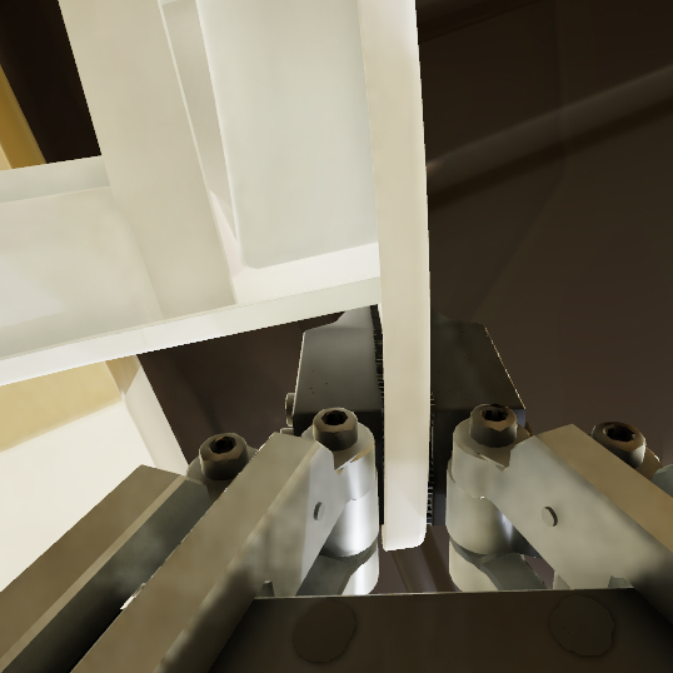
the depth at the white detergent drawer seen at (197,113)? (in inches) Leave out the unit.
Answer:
5.4
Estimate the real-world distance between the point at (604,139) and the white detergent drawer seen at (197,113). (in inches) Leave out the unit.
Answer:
21.2
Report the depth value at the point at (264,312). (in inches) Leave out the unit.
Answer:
3.8
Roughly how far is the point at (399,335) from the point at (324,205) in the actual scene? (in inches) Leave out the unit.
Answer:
1.4
